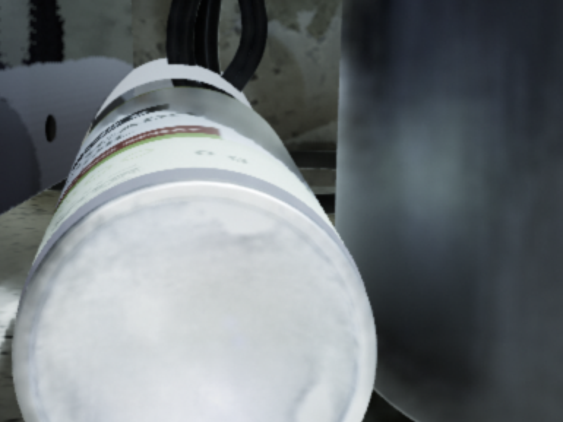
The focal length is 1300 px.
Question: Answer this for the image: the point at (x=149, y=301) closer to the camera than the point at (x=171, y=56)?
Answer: yep

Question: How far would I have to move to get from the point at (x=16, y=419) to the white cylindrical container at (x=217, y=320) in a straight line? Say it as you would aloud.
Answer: sixty-six millimetres

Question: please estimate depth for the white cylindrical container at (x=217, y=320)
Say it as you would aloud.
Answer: one hundred ninety-four millimetres

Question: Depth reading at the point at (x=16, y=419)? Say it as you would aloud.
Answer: two hundred forty-one millimetres

